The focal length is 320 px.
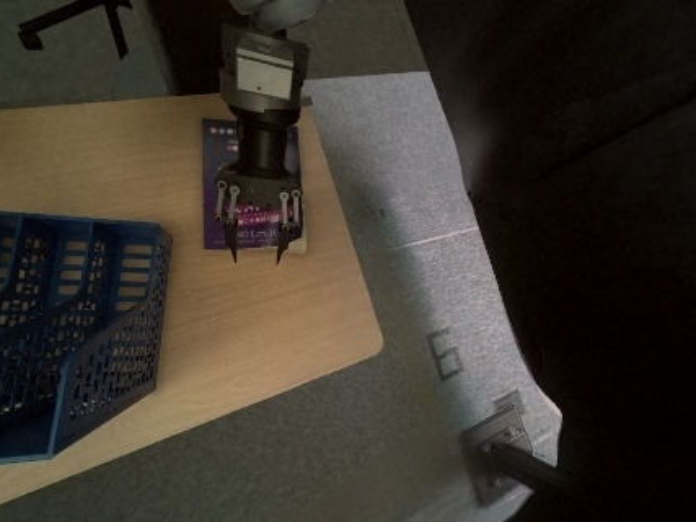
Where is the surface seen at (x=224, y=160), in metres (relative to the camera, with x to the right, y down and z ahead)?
(-0.243, -0.191, 0.611)

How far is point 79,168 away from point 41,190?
0.063 meters

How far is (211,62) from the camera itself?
65.1 centimetres

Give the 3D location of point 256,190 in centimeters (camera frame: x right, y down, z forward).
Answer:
(-10.4, -7.8, 35.2)

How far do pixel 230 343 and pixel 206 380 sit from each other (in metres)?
0.070

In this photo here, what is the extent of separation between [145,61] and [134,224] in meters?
0.739

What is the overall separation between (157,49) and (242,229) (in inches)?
14.50

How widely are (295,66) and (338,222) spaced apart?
0.397 metres

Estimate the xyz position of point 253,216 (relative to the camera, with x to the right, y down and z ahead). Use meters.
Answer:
(-0.186, -0.084, 0.605)

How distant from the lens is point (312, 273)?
2.054ft

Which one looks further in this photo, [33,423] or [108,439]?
[108,439]

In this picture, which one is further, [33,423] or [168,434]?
[168,434]

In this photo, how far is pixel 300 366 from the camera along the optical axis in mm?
588

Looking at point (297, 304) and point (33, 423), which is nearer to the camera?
point (33, 423)

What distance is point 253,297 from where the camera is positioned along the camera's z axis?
58.8cm

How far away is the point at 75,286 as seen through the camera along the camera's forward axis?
51.7cm

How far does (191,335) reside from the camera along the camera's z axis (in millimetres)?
549

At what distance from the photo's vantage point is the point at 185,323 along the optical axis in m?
0.549

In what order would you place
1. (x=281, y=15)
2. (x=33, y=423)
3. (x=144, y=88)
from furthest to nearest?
(x=144, y=88) → (x=33, y=423) → (x=281, y=15)

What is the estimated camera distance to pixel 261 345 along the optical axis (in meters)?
0.576

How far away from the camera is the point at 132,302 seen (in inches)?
21.02

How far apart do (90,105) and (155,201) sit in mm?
207

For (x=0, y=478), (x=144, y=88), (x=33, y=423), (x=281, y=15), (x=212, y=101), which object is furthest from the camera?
(x=144, y=88)
